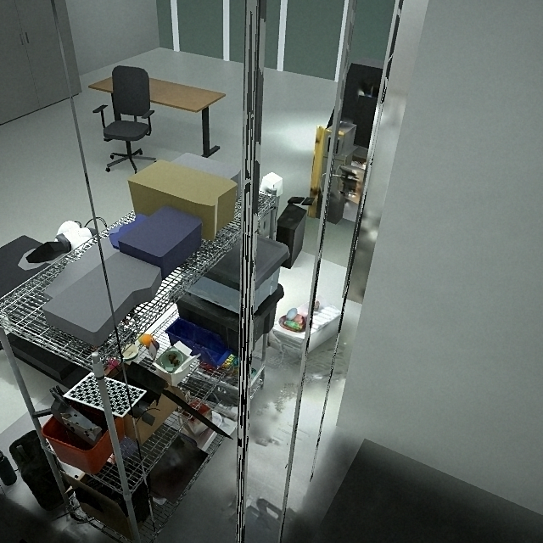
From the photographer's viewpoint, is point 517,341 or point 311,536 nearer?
point 517,341

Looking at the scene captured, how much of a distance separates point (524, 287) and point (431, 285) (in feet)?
1.339

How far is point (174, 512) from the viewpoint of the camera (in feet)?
9.303

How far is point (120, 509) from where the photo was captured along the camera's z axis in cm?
230.7

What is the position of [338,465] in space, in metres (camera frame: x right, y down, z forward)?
(0.420, 1.221, 3.119)

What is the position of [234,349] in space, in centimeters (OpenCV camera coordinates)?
(-20.7, 44.1, 278.3)

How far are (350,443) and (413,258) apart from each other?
4.847 ft

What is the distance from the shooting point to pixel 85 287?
184.1 cm

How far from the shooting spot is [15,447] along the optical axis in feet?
8.799

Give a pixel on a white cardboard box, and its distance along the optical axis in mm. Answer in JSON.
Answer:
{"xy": [169, 377], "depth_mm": 2569}

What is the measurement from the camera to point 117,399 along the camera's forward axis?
2.186 m

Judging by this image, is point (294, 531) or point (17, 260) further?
point (17, 260)

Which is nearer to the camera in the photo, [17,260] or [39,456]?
[39,456]

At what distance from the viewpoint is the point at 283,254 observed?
2627mm

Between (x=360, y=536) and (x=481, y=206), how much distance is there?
193.1cm

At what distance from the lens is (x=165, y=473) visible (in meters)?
2.621

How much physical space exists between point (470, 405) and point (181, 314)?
168.9cm

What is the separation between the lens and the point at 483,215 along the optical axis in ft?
6.970
